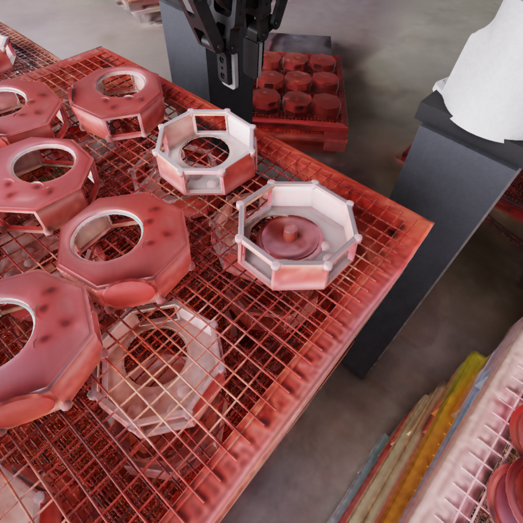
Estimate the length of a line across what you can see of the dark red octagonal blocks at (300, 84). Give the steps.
Real size: about 36.0 cm
Endpoints: (256, 81), (338, 88)
Apparent size = sqrt((338 - 256)^2 + (88 - 81)^2) = 82 px
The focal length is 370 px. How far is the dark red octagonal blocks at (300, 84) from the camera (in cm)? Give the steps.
Depth = focal length * real size / apparent size = 370 * 36.0 / 82 = 162.4 cm
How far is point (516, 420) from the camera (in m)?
0.344
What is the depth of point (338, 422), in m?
1.044
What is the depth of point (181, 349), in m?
0.317
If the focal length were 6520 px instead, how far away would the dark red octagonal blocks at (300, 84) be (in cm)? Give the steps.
Depth = focal length * real size / apparent size = 6520 * 36.0 / 82 = 2862.4 cm
